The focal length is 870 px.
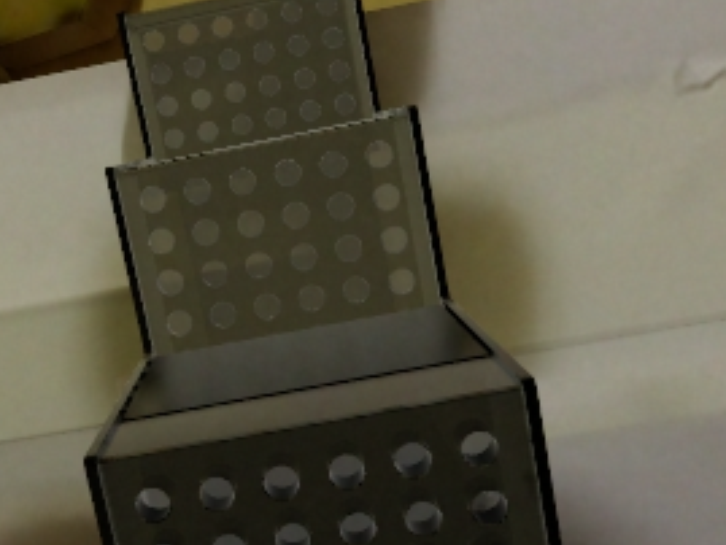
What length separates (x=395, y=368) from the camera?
0.313 metres

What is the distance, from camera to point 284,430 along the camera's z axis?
26.7cm

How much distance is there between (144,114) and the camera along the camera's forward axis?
0.496m

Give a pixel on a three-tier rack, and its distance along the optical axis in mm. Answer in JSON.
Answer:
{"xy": [373, 406], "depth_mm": 280}

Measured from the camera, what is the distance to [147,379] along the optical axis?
35.4 cm

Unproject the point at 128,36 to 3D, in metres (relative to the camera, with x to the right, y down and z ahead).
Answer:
(-0.137, -0.137, 0.490)

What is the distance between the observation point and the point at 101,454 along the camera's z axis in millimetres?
268

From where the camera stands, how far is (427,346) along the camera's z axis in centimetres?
33.4

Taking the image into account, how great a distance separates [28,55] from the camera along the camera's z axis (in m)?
1.344

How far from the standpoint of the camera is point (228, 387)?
323 mm

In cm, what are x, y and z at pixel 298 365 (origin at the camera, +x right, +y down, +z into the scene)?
(-2.6, 3.6, 33.7)
